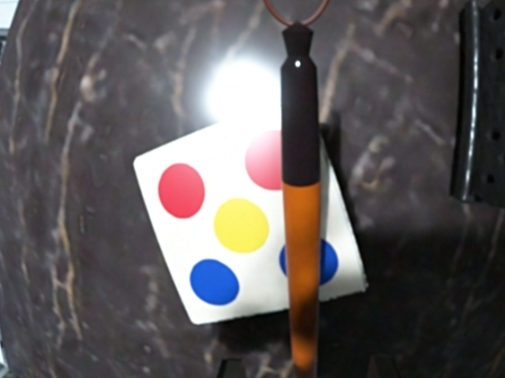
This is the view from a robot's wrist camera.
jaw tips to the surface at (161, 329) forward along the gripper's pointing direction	5.3 centimetres
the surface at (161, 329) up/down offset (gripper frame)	2.5 centimetres down
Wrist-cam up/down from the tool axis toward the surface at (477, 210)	up
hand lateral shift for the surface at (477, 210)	8.7 centimetres to the right
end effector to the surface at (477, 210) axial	5.2 centimetres
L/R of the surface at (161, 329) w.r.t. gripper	left
